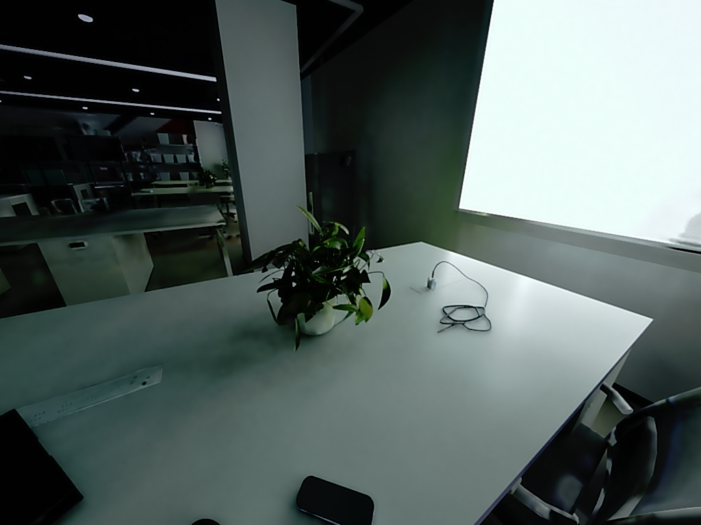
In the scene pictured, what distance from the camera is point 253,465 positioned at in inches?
18.01

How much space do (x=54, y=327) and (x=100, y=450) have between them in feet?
2.138

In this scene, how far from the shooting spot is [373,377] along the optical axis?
64.5cm

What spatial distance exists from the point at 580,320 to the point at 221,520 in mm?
1129

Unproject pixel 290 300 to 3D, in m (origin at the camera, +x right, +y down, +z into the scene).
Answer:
(-0.155, 0.098, 0.647)

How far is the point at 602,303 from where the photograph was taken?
0.974 metres

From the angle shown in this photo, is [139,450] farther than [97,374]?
No

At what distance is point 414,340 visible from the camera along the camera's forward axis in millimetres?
776

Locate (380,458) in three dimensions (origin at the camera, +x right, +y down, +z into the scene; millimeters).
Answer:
(57, 367, 468)

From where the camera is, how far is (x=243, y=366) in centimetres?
67.9

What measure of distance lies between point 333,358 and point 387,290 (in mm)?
277

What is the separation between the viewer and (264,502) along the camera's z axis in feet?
1.338

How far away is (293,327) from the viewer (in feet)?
2.762

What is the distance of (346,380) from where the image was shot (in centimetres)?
63.5

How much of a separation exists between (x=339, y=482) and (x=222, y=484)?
7.93 inches

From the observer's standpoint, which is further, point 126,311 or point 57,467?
point 126,311

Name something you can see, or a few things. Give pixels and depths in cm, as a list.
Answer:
- small dark rounded block (311, 494): 40.4 cm
- green plant (309, 299): 64.5 cm
- thin coiled cable (460, 321): 86.1 cm

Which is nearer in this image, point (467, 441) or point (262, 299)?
point (467, 441)
